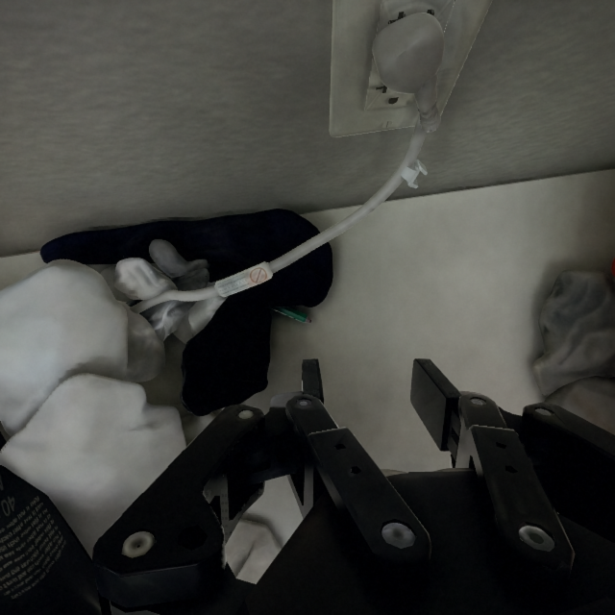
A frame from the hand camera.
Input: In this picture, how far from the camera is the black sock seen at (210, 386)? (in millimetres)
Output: 253 mm
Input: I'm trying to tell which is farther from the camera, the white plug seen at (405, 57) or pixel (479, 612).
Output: the white plug seen at (405, 57)
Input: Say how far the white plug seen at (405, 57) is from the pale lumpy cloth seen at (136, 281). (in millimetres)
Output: 212 mm
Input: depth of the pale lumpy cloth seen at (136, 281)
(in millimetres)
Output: 267 mm
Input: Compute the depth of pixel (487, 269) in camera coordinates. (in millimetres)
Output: 328 mm
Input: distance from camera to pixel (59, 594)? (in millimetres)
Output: 169 mm
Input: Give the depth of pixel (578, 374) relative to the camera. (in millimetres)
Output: 284 mm
